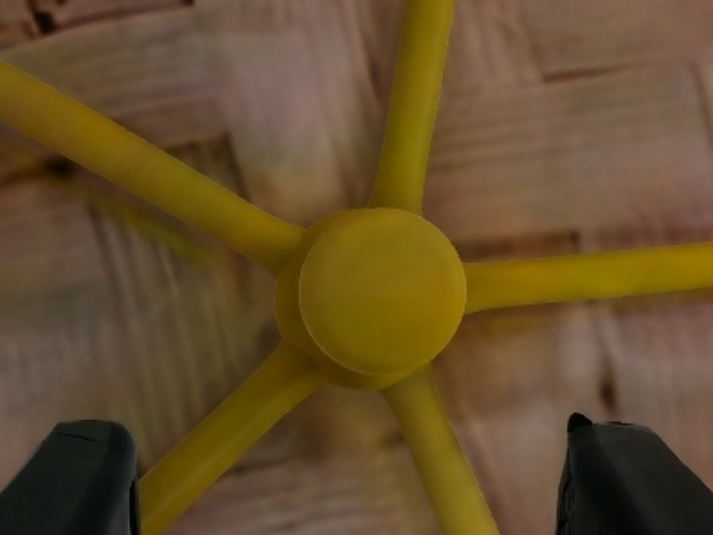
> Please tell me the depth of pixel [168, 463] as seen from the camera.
about 0.141 meters
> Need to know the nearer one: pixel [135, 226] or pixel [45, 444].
pixel [45, 444]
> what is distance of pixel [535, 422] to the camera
about 0.146 meters
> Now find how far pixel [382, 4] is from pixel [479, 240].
about 0.023 meters
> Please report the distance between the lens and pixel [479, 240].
about 0.146 meters
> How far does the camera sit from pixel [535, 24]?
about 0.150 meters
